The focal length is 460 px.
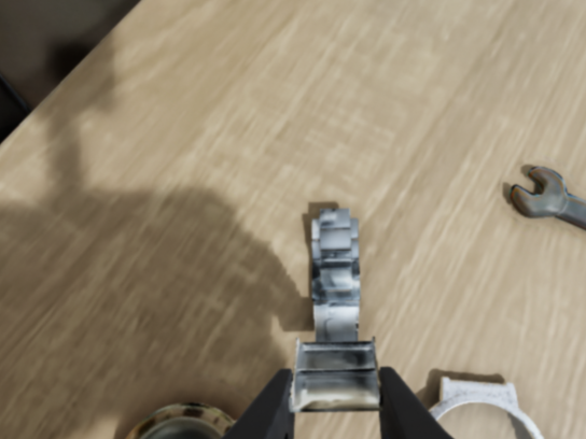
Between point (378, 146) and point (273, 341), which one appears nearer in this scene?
point (273, 341)

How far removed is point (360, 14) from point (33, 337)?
21.6 cm

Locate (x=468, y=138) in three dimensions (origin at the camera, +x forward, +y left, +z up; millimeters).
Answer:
(208, -82, 38)

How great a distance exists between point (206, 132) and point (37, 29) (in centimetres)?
55.5

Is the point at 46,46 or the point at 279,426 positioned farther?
the point at 46,46

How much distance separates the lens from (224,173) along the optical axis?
213 millimetres

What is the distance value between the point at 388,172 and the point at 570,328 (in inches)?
3.90

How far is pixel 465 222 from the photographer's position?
0.630 feet

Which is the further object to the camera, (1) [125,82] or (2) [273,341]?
(1) [125,82]

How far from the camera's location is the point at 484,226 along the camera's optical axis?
0.190m

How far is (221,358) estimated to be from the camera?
180 mm

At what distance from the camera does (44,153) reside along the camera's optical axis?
0.226 m

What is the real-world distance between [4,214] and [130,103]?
76mm

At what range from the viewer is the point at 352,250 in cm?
18.7

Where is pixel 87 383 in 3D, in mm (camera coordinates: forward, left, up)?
(182, 79, -64)

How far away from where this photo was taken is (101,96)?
237mm

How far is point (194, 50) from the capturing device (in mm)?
244

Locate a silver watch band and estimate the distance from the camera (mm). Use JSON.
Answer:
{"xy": [329, 359], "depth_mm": 117}
